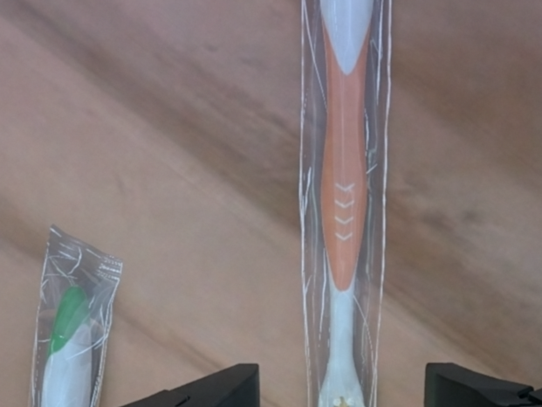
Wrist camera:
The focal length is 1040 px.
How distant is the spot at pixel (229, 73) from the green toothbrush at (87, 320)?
0.070m
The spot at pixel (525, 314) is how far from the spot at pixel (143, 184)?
0.106m
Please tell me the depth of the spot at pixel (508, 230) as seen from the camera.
0.266m
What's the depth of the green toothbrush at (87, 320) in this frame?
0.259m
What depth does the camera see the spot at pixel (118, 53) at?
0.252m
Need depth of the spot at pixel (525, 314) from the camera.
0.273m
